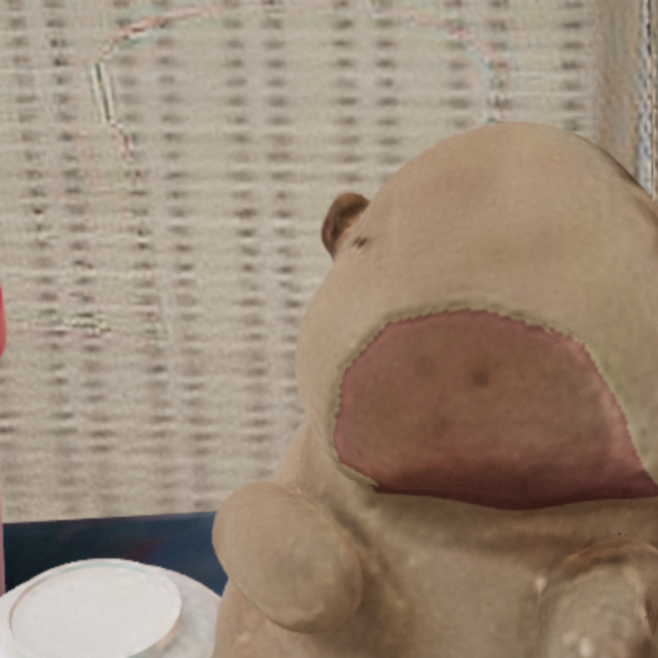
Q: Roughly how much farther back than the brown capybara plush at column 413, row 570 is the spot at pixel column 45, row 220? A rough figure will do.
A: The range offset of the spot at pixel column 45, row 220 beyond the brown capybara plush at column 413, row 570 is 0.8 m.
Q: For the log: distance between the brown capybara plush at column 413, row 570 and the spot at pixel column 129, row 333? A rough figure will do.
A: The vector from the brown capybara plush at column 413, row 570 to the spot at pixel column 129, row 333 has a length of 0.9 m.
Q: Check which of the spot at pixel column 129, row 333 and the spot at pixel column 0, row 331 is farther from the camera.
A: Given the spot at pixel column 129, row 333 and the spot at pixel column 0, row 331, the farther one from the lens is the spot at pixel column 129, row 333.
Q: Work out how far the spot at pixel column 53, row 393 is from the camera's viewpoint. A rough figure will do.
A: Relative to the camera, the spot at pixel column 53, row 393 sits at a depth of 1.5 m.
Q: If you measured straight from the spot at pixel column 0, row 331 to the spot at pixel column 93, row 299 with a ruler, what would you get? A rough figure will do.
A: The estimated distance from the spot at pixel column 93, row 299 to the spot at pixel column 0, row 331 is 0.7 m.
